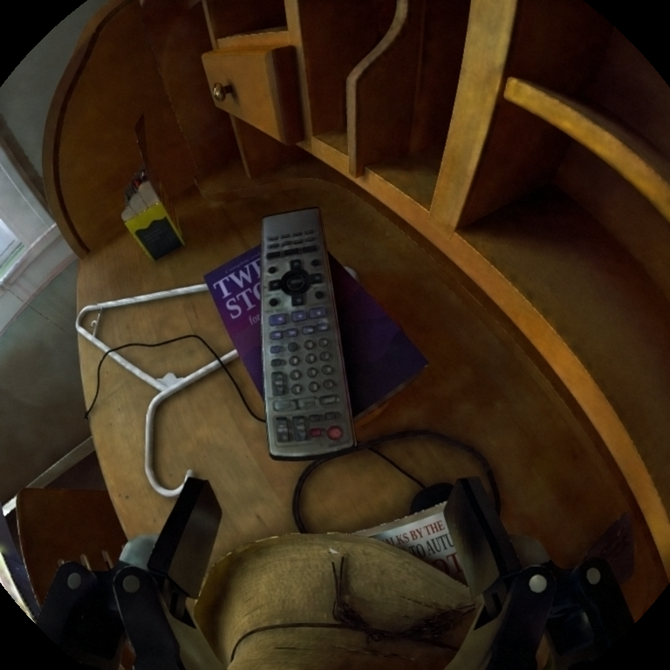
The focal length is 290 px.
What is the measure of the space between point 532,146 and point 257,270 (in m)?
0.216

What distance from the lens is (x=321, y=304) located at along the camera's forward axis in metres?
0.188

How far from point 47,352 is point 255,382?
0.773 meters

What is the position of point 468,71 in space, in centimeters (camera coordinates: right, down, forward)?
(4.9, -9.7, 6.5)

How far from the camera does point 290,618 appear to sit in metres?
0.129

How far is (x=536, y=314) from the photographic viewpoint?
10.9 centimetres

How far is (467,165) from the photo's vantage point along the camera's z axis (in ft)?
0.321

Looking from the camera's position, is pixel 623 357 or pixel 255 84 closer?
pixel 623 357

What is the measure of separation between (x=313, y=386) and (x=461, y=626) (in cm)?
21.3

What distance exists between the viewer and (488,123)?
0.076 m

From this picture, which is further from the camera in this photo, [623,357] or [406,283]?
[406,283]

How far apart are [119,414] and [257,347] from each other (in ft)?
0.703

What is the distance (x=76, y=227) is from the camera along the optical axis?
33.0 cm

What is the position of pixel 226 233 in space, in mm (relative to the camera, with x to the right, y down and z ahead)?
(-152, -142, 364)

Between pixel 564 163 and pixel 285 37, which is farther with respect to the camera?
pixel 564 163

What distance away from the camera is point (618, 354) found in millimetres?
95

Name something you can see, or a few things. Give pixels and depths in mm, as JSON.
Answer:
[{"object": "white clothes hanger", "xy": [169, 379], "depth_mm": 264}, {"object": "remote control", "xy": [294, 236], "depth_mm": 213}]

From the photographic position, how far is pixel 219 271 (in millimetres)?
232
